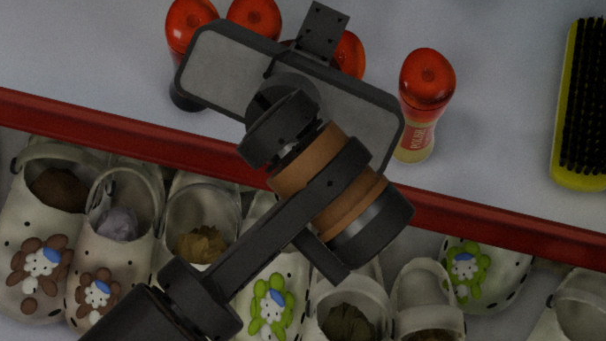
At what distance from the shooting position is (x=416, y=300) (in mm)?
1852

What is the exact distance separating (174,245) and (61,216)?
0.356 ft

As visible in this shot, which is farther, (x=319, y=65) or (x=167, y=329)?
(x=319, y=65)

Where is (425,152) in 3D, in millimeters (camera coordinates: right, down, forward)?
(95, -14, 1526)

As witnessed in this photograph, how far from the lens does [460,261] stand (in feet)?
5.99

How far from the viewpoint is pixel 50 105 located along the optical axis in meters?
1.54

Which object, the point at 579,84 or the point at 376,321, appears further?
the point at 376,321

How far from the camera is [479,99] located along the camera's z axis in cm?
156.1

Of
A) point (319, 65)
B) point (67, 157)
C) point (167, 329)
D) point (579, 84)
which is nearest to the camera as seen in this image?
point (167, 329)

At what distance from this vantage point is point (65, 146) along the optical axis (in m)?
1.83

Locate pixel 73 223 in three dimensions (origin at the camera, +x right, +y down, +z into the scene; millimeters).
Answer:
(-213, 49, 1816)

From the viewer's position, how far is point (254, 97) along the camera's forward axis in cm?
112.5

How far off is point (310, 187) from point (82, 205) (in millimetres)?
797

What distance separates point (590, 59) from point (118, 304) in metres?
0.61

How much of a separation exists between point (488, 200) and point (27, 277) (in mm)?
490

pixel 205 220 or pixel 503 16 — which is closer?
pixel 503 16

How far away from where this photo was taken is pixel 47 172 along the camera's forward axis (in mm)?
1841

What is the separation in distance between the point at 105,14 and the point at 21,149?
36.3cm

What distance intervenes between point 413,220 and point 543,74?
0.522ft

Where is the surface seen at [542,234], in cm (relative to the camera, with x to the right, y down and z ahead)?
(18.9, 5.0, 153.6)

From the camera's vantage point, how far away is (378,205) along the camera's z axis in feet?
3.51

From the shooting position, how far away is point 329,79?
121.3 cm

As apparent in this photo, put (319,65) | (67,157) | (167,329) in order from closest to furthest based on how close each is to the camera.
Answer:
1. (167,329)
2. (319,65)
3. (67,157)
